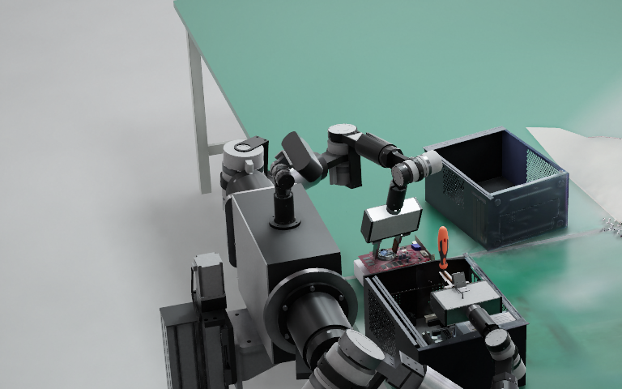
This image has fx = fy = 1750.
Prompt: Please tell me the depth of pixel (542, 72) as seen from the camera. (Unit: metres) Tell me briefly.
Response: Around 5.6 metres.

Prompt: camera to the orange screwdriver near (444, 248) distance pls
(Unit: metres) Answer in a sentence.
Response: It's roughly 4.0 metres from the lens.

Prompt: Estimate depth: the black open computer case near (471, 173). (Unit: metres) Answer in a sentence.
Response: I'd say 4.9 metres.

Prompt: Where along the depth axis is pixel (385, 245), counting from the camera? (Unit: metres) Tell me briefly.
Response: About 4.7 metres from the camera.

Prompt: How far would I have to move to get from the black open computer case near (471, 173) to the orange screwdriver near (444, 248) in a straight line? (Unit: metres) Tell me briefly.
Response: Roughly 0.9 metres in a straight line.

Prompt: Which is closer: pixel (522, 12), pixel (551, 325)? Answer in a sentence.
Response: It's pixel (551, 325).

